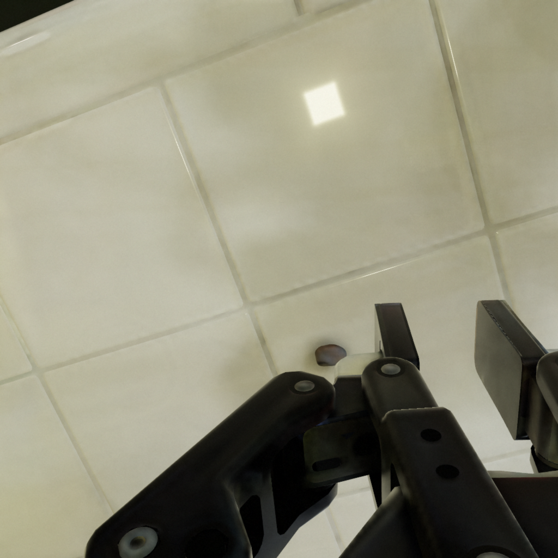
Vertically, in the gripper's view, how far is the surface at <489, 440> from the jaws' center line? Use inches. Roughly is fine. Reply in plain English.
=> In the gripper's frame, the surface at <489, 440>'s up/down displacement from the approach line is 4 in down.
Looking at the gripper, is the surface at <202, 236> off to its left or its right? Reply in plain English.
=> With the gripper as reference, the surface at <202, 236> sits to the left.
How deep is the surface at <79, 183> relative to the fingertips, in the gripper's pointing direction? Use inches. Roughly is fine. Reply in plain English.
=> The surface at <79, 183> lies ahead of the gripper tips, along the gripper axis, by 4 in.
